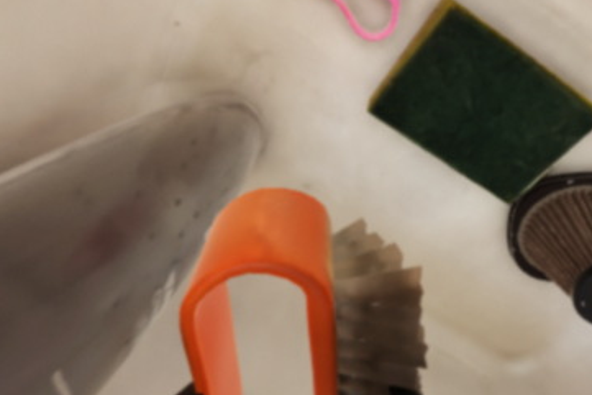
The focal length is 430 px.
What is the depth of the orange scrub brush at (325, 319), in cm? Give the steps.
Real size ≈ 4.5 cm
Edges: (178, 319), (421, 319)
Size in the image = 421 − 178 = 243 px
Distance from the camera = focal length × real size ÷ size in the image = 430 × 4.5 ÷ 243 = 8.0 cm
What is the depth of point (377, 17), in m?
0.264
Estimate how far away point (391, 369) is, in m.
0.088
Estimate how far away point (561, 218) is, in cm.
27.3
